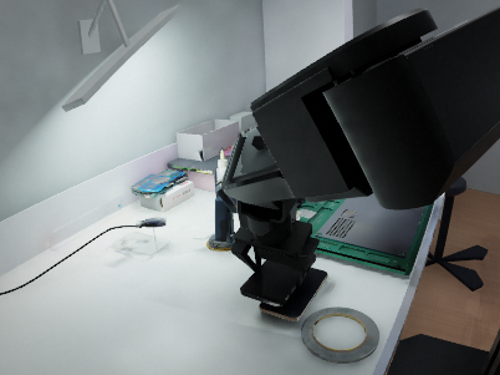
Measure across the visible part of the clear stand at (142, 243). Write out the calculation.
Actual size ≈ 11.7 cm
Edge pixels: (113, 248), (167, 239)
Size in the image = √((167 - 113)² + (248 - 239)²) = 55 px
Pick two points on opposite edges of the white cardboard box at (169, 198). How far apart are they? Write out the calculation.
Actual size ≈ 13.7 cm
Edge pixels: (144, 207), (193, 190)
Size in the image = √((193 - 144)² + (207 - 190)²) = 52 px
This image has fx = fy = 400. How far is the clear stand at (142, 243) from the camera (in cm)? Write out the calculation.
Distance from the camera = focal length · actual size / size in the image = 400 · 11.7 / 55 = 85.1 cm
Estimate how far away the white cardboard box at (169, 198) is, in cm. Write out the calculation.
Distance from the camera = focal length · actual size / size in the image = 400 · 13.7 / 52 = 105.4 cm
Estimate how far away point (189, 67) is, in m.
1.11
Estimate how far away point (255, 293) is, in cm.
59.3
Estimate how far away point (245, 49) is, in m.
1.33
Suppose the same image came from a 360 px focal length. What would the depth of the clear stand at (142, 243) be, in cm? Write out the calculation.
Distance from the camera = focal length · actual size / size in the image = 360 · 11.7 / 55 = 76.6 cm
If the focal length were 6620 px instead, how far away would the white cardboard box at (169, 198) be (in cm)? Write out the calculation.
Distance from the camera = focal length · actual size / size in the image = 6620 · 13.7 / 52 = 1744.1 cm
